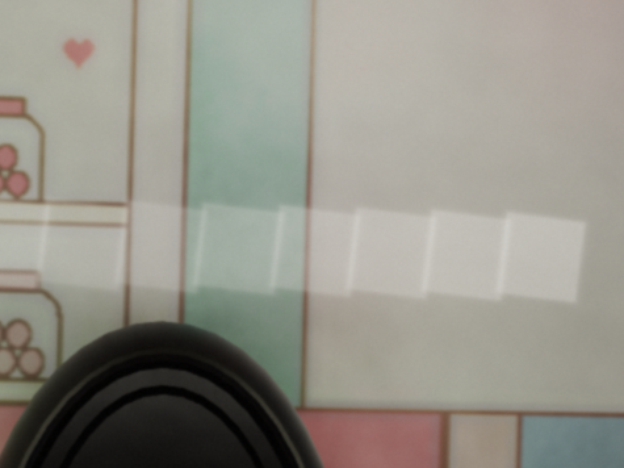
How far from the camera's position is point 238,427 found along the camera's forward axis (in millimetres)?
102

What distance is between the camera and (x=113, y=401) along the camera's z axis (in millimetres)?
99

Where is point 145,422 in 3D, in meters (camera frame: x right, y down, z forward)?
(-0.019, 0.022, 0.099)

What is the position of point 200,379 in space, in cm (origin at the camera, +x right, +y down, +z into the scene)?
(-1.3, 1.8, 10.2)

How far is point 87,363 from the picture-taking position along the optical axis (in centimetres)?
10.0

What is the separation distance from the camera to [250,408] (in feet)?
0.34

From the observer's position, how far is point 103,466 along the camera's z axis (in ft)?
0.32

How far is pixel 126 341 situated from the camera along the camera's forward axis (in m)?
0.10

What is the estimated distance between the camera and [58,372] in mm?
102

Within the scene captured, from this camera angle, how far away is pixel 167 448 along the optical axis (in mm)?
99

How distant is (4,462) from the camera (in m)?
0.10

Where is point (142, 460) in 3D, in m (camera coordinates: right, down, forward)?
(-0.020, 0.027, 0.098)
